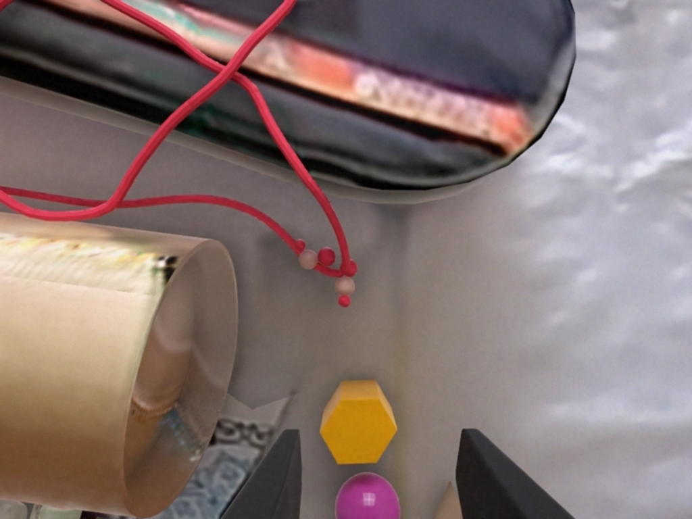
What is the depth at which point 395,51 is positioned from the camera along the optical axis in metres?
0.086

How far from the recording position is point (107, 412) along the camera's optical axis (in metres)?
0.068

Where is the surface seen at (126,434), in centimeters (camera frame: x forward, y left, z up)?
(9.8, 5.4, -4.3)

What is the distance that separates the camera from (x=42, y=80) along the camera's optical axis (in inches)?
3.10

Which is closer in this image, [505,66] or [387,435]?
[505,66]

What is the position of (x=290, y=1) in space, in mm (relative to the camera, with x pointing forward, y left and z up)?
(81, 11, 52)

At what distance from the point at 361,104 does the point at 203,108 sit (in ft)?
0.105

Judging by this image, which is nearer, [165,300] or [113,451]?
[113,451]

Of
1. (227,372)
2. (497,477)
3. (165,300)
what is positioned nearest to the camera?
(497,477)

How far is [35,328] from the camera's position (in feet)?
0.232

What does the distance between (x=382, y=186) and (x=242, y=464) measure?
0.105m

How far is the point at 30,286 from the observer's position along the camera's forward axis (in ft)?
0.246

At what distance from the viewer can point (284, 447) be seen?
0.071 m

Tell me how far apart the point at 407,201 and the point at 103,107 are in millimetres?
66

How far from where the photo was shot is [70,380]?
0.069 m

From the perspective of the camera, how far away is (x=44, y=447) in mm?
69

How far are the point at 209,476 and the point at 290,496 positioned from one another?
8.0 centimetres
